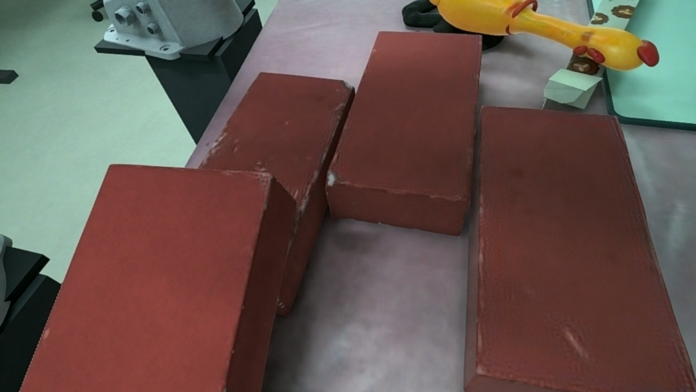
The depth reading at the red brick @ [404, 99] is 0.37 meters.
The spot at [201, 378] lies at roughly 0.19 meters from the camera.
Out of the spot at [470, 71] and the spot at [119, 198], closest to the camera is the spot at [119, 198].
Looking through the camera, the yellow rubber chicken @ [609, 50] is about 0.36 meters away.
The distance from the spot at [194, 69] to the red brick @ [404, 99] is 0.38 meters.
